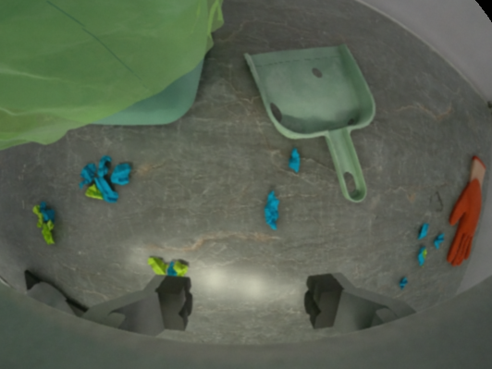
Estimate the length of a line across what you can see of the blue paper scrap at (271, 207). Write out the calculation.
Actual size ≈ 3.8 cm
Opposite edges: (270, 225), (272, 191)
Size in pixels = √((272 - 270)² + (225 - 191)²) = 34 px
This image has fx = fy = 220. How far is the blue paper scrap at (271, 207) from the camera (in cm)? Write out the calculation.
Distance from the camera = focal length · actual size / size in pixels = 220 · 3.8 / 34 = 24.6 cm
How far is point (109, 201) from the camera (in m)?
0.24
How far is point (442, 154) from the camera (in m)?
0.24
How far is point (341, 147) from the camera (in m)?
0.21
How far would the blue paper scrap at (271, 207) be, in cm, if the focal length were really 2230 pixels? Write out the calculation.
Distance from the camera = focal length · actual size / size in pixels = 2230 · 3.8 / 34 = 249.2 cm
